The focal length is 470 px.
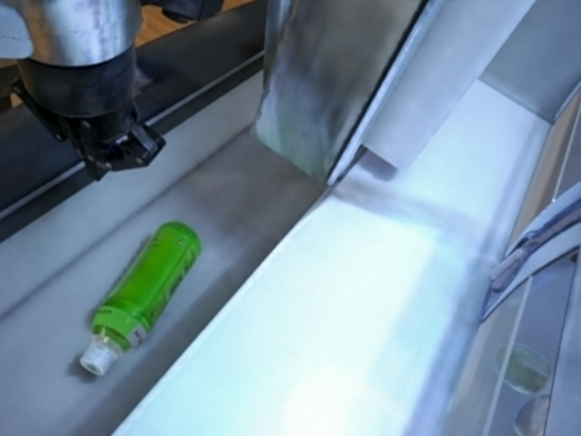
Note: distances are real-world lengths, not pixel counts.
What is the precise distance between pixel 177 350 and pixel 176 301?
6.6 centimetres

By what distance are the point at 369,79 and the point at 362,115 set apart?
0.041 meters

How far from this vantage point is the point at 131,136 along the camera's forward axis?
353 mm

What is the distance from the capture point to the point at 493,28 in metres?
0.400

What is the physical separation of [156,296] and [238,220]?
21.3cm

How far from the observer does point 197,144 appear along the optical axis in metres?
0.709

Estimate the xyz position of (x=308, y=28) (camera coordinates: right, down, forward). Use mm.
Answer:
(16, -178, 442)

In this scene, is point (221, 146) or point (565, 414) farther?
point (221, 146)

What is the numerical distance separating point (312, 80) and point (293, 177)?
344 millimetres

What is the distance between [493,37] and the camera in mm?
404

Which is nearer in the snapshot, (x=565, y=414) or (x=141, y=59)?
(x=565, y=414)

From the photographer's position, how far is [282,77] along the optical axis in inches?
19.24

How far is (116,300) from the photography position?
0.516 metres

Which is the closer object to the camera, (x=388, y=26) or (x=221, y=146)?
(x=388, y=26)

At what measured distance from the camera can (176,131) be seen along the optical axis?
62.2 centimetres

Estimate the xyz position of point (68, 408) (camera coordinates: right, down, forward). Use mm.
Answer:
(-237, 203, 492)

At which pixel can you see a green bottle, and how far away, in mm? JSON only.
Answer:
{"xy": [132, 297], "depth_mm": 522}

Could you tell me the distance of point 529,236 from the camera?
45.8 centimetres
